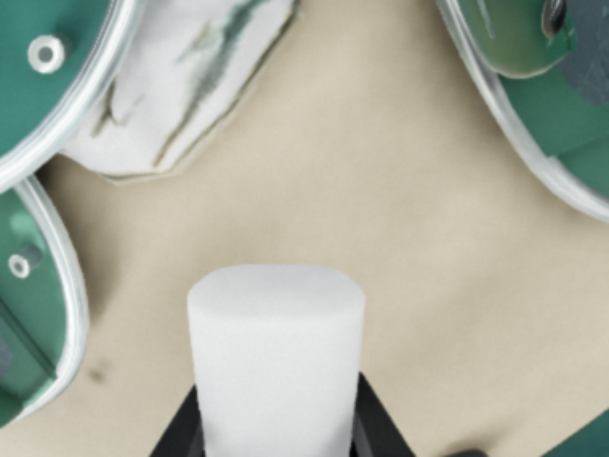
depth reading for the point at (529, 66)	11 cm
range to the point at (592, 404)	22 cm
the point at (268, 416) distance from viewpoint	10 cm
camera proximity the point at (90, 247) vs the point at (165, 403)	the point at (90, 247)
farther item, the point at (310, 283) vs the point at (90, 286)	the point at (90, 286)
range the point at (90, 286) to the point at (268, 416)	14 cm
